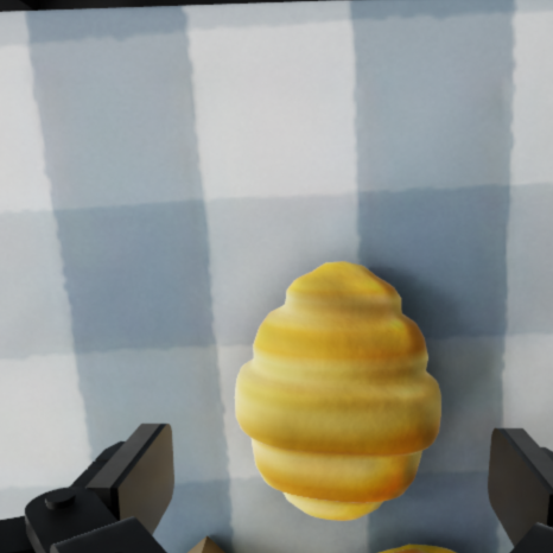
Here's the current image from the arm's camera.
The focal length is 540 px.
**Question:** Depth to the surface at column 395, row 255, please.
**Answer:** The surface at column 395, row 255 sits about 19.0 cm away.

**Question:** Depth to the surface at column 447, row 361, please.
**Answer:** The surface at column 447, row 361 sits about 19.3 cm away.

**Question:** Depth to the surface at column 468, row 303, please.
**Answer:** The surface at column 468, row 303 sits about 19.0 cm away.

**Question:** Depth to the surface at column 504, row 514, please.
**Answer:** The surface at column 504, row 514 sits about 12.3 cm away.

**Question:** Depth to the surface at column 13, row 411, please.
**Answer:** The surface at column 13, row 411 sits about 21.1 cm away.

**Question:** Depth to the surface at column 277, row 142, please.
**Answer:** The surface at column 277, row 142 sits about 18.9 cm away.

